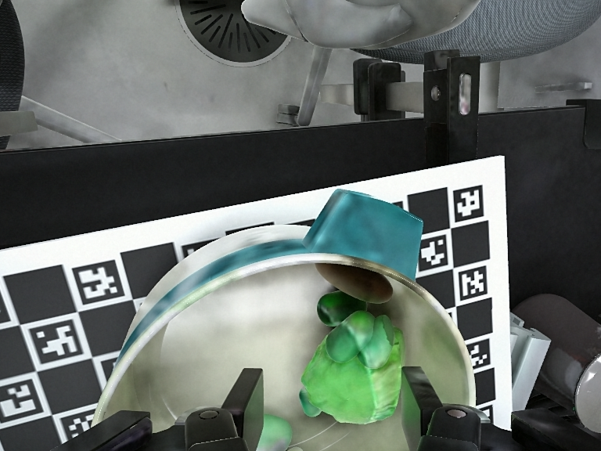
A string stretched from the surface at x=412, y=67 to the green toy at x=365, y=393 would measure 100 cm.
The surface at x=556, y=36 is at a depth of 59 cm.
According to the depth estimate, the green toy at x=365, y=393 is 18 cm from the camera.
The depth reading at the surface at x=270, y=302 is 19 cm.
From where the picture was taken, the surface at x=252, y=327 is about 20 cm away.
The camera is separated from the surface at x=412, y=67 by 104 cm.
